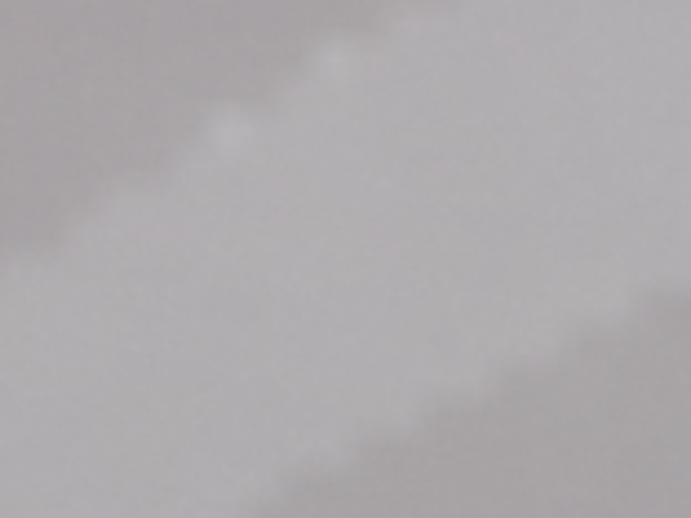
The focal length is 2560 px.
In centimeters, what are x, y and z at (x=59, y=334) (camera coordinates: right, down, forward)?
(-8.1, 2.1, 72.8)

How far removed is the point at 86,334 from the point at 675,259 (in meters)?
0.168

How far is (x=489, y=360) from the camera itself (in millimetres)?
717

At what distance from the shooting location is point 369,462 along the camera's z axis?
745mm

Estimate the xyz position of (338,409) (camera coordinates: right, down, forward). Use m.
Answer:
(-0.002, 0.043, 0.734)

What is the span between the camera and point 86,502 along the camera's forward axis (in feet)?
2.519

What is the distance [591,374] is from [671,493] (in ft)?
0.163

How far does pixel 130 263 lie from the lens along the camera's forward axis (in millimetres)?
709

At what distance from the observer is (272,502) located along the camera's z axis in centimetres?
75.9

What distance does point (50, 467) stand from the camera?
0.760 m

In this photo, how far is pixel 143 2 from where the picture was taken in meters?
0.655

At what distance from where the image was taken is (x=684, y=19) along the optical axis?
2.104ft

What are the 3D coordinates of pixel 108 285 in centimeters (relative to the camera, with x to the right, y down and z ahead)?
(-6.6, 0.7, 71.5)

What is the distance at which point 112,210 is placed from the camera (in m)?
0.698
